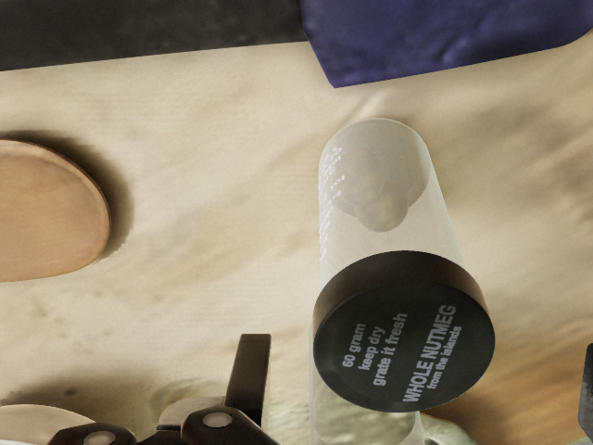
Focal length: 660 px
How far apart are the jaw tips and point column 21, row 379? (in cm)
25.1 cm
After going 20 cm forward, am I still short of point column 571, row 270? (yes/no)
no
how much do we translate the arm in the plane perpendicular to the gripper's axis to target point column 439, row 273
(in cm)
right by 0.6 cm, then up by 1.9 cm
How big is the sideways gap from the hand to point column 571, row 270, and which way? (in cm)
right by 9.4 cm
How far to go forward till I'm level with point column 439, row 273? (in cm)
1.0 cm
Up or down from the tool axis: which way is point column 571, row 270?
down
